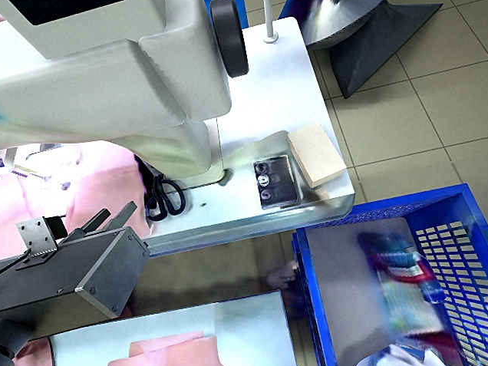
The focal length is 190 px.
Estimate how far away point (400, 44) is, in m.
1.255
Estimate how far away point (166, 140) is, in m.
0.307
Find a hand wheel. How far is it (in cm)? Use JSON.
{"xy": [234, 57], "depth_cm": 22.8}
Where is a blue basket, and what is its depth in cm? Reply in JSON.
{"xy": [424, 211], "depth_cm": 59.0}
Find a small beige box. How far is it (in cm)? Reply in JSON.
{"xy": [314, 166], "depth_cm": 34.2}
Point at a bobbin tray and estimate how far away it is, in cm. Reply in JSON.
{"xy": [287, 195], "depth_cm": 36.2}
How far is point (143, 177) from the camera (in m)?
0.409
